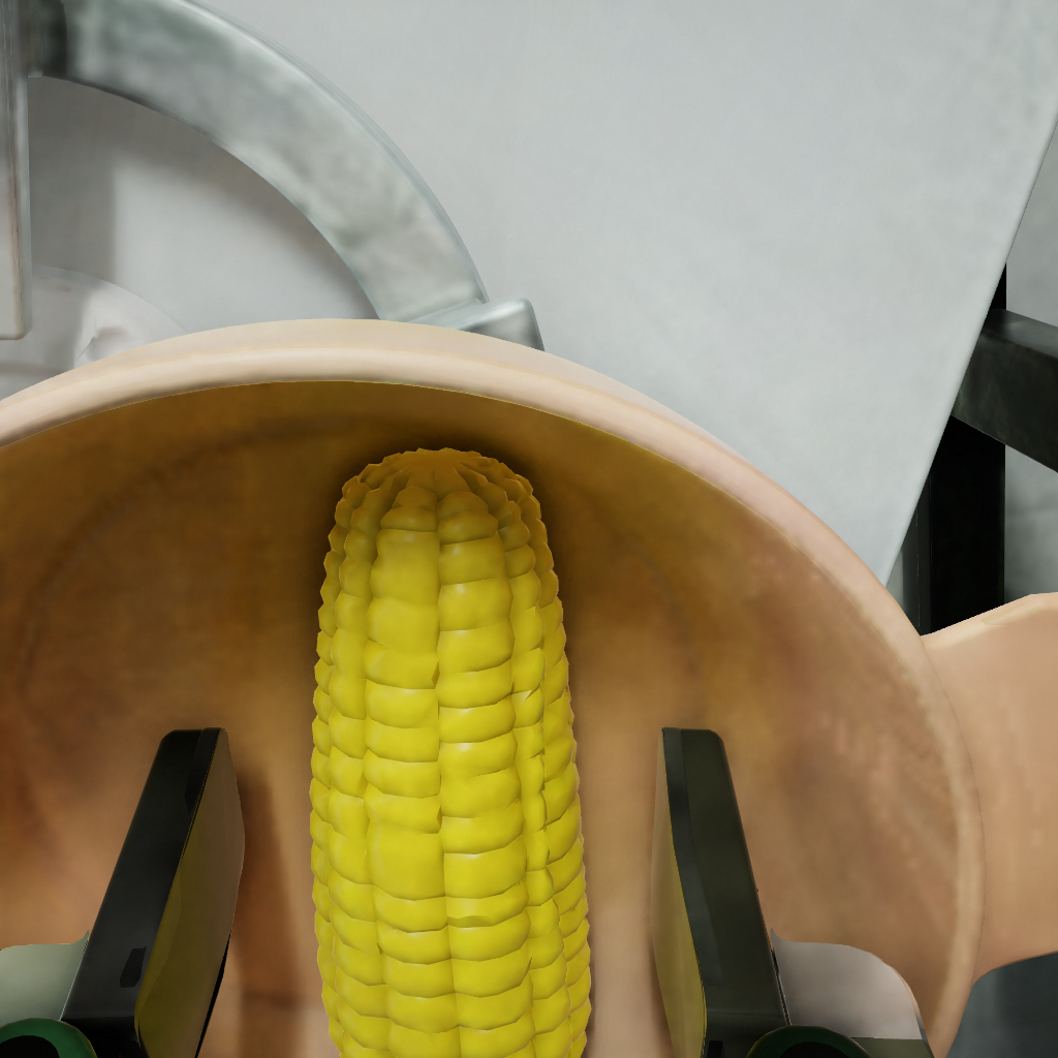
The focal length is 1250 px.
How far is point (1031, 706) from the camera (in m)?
0.110
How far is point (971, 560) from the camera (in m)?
1.079
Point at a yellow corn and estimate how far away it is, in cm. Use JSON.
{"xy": [459, 576], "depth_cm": 12.2}
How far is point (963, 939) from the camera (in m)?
0.117
